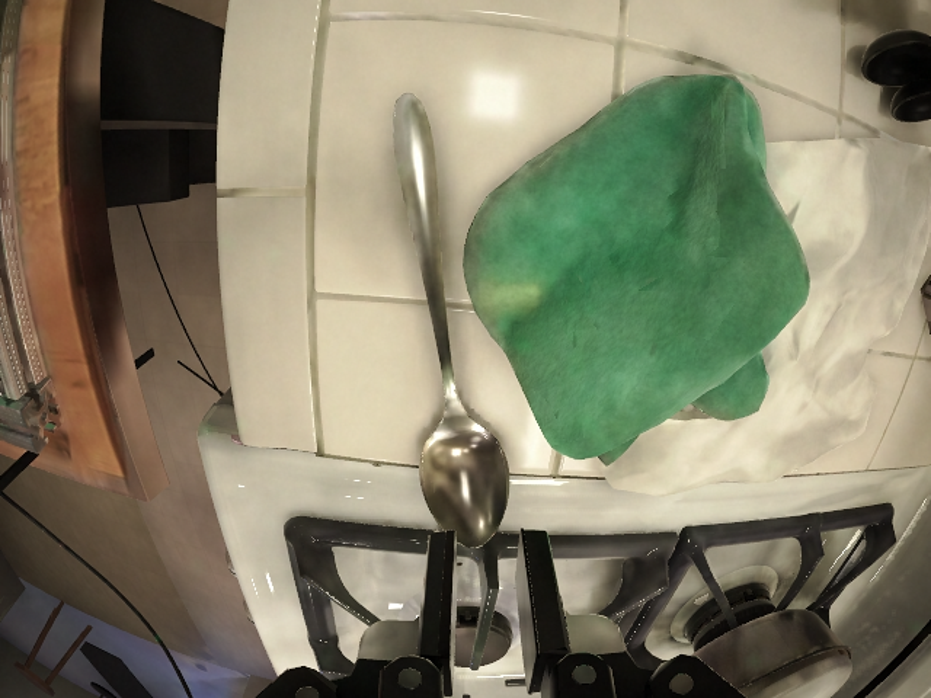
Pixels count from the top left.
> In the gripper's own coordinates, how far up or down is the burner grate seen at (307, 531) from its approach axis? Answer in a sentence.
The up/down move of the end effector in its own frame that lines it up with the burner grate seen at (307, 531) is 84 millimetres down.
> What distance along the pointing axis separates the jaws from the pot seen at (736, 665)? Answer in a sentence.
Along the gripper's pointing direction, the pot seen at (736, 665) lies ahead of the fingertips by 33 millimetres.
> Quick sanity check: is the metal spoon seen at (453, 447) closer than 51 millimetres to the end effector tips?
No.
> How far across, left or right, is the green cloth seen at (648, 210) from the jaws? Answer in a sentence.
Taken left-right from the claw, the green cloth seen at (648, 210) is located 61 millimetres to the right.
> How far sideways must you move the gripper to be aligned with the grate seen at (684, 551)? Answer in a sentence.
Lining my fingers up with the grate seen at (684, 551) takes a sideways move of 125 millimetres to the right.
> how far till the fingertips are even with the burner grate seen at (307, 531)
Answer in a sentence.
Depth-wise, along the approach, the burner grate seen at (307, 531) lies in front of the fingers by 85 millimetres.
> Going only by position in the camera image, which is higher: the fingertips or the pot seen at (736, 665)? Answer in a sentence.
In the camera image, the fingertips appear higher than the pot seen at (736, 665).
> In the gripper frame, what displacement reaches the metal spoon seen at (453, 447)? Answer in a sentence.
In the end effector's own frame, reaching the metal spoon seen at (453, 447) takes a move of 11 millimetres to the left, 26 millimetres down and 86 millimetres forward.
